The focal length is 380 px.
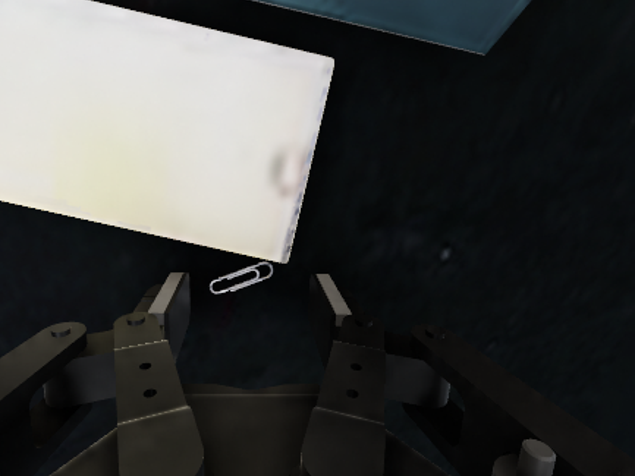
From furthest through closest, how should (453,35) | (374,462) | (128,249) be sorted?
(128,249)
(453,35)
(374,462)

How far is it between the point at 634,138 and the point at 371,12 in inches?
5.44

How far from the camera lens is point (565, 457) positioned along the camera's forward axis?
0.076m

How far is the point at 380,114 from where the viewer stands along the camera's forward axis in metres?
0.153

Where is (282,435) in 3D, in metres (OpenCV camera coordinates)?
(-0.007, 0.037, 0.073)

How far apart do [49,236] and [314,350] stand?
124 mm

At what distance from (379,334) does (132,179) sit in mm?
92

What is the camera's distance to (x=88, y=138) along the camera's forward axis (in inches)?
4.49

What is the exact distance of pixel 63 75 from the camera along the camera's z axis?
0.107 metres

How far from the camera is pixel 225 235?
13.2 cm

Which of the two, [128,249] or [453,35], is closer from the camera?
[453,35]

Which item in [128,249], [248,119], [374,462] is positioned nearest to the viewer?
[374,462]

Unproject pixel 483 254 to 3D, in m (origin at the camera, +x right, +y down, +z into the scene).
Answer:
(0.068, 0.006, 0.177)

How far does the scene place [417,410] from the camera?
113mm

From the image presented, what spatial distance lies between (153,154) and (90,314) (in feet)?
0.269

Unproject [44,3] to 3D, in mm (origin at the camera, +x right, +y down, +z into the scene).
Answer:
(-83, -72, 101)

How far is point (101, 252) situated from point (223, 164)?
0.227ft

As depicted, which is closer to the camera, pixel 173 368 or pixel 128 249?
pixel 173 368

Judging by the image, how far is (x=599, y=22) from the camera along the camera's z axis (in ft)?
0.521

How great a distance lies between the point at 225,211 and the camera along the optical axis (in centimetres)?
12.9

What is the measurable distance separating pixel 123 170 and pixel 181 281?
4.5 cm

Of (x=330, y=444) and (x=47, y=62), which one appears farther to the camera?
(x=47, y=62)

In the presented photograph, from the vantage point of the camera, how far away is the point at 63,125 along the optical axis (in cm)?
11.2
